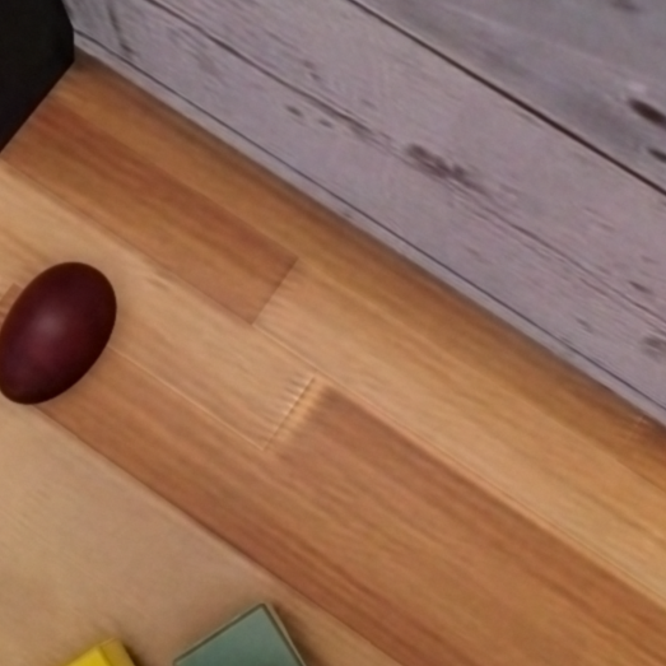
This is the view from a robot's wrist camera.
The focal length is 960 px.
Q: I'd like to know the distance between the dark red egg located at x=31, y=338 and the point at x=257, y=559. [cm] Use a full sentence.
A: A string stretched from the dark red egg located at x=31, y=338 to the point at x=257, y=559 would measure 9.7 centimetres.
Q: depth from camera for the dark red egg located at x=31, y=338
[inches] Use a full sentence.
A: The dark red egg located at x=31, y=338 lies at roughly 11.4 inches from the camera.
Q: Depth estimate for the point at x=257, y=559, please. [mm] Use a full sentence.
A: Measured from the camera, the point at x=257, y=559 is 291 millimetres away.
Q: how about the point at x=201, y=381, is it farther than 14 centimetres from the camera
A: yes
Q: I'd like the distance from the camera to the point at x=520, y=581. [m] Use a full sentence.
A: In camera coordinates, the point at x=520, y=581 has a depth of 0.293 metres.
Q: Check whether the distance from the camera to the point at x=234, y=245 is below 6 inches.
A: no
